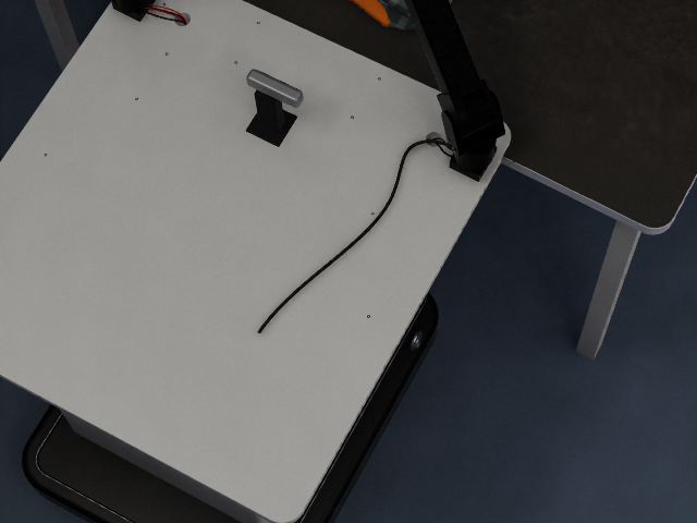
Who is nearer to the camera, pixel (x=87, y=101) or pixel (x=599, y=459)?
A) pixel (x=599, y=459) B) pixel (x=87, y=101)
B

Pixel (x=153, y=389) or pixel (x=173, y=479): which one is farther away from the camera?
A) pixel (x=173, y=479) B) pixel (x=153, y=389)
A

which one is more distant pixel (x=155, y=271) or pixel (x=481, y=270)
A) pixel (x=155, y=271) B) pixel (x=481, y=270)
B

